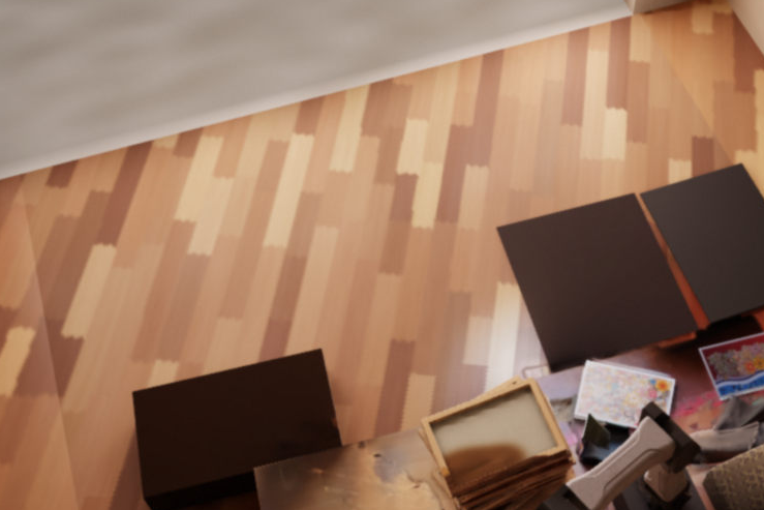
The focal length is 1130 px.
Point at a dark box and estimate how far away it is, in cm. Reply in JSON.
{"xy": [216, 450], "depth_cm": 223.9}
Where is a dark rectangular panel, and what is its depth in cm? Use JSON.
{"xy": [623, 279], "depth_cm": 260.1}
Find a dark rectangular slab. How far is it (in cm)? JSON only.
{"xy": [745, 262], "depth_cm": 263.1}
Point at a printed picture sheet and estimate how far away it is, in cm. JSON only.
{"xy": [747, 363], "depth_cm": 248.5}
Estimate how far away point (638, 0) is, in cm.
305.1
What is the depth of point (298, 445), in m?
2.250
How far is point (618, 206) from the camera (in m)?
2.719
